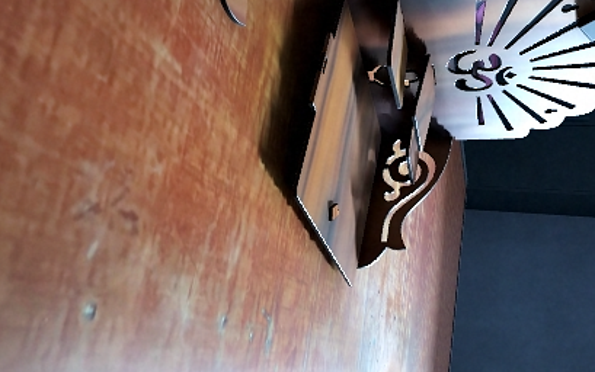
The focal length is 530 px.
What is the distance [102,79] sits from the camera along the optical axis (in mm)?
192

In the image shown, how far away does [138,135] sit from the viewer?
21.2 centimetres

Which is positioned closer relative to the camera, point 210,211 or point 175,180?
point 175,180

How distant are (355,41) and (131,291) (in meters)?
0.295

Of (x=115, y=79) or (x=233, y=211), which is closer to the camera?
(x=115, y=79)

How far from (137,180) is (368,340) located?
0.463 metres

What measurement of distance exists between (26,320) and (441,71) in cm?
37.6

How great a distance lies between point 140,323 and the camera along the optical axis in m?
0.216

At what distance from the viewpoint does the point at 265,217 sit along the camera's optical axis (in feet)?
1.064

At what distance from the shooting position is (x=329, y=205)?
0.392 metres

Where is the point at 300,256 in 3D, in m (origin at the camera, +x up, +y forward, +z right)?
(-0.052, 0.384, 0.003)

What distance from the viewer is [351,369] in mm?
540

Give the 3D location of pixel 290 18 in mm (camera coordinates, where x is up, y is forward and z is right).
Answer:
(107, 346, -4)

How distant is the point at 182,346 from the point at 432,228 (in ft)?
3.116

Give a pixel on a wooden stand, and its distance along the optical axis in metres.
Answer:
(336,140), 0.399 metres

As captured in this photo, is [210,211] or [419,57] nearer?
[210,211]

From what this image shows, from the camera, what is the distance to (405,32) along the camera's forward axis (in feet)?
1.371

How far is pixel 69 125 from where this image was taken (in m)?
0.179
